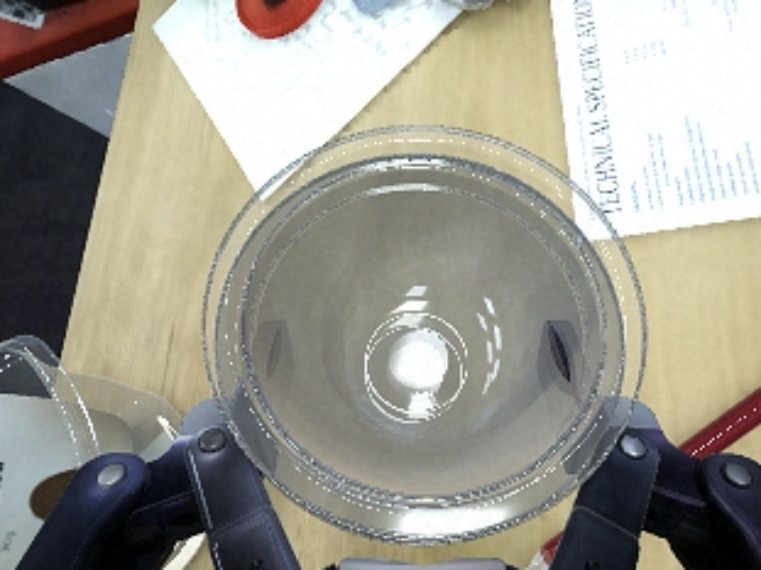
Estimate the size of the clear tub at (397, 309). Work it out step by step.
Physical size ~ 9.4 cm
Edges: (203, 333), (648, 333)
Size in the image = 648 - 203 = 445 px
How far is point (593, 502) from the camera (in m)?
0.091
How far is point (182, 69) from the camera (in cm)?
46.5
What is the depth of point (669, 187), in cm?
27.1
